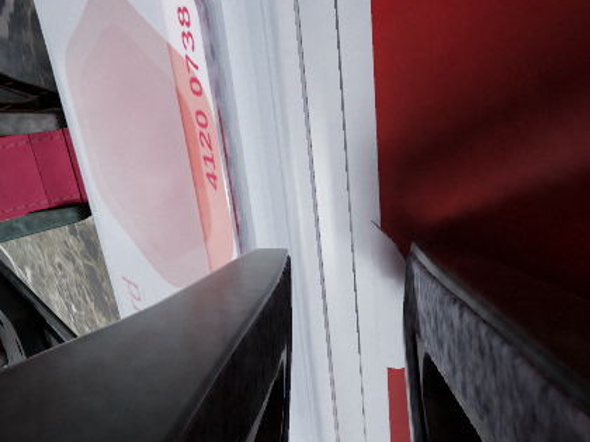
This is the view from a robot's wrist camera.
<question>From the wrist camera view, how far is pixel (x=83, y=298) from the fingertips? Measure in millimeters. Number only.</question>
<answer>186</answer>
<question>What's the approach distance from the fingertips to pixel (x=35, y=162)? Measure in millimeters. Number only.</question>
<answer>79</answer>
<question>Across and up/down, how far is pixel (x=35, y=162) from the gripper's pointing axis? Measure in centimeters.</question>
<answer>left by 7.3, then down by 1.3</answer>
